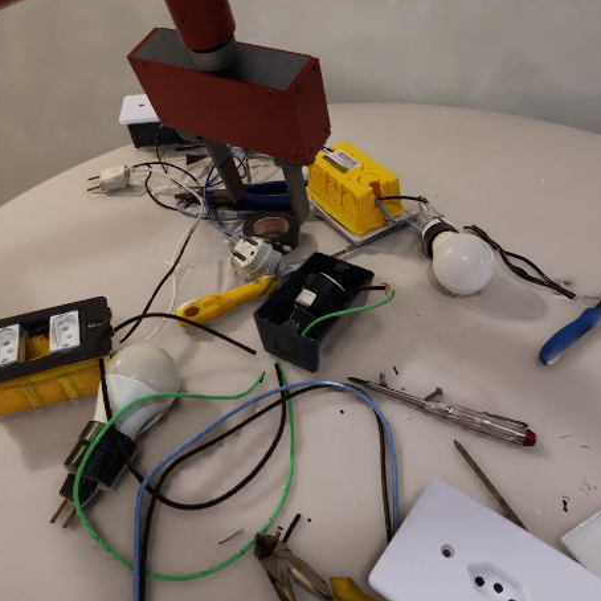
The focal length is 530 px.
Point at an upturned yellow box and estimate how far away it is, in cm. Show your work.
Position in the image: (356, 183)
Endpoints: (337, 226), (382, 166)
Span in pixels = sqrt((382 - 337)^2 + (226 - 166)^2) = 75 px
Physical span: about 8.3 cm
Depth = focal length * physical span / span in pixels = 530 * 8.3 / 75 = 58.7 cm
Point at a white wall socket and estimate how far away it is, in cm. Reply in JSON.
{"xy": [461, 542], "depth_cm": 30.2}
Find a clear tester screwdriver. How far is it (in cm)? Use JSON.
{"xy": [516, 436], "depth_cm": 40.3}
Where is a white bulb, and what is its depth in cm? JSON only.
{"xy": [441, 238], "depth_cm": 54.1}
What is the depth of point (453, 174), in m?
0.710
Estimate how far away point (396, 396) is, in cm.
43.6
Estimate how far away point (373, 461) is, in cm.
40.3
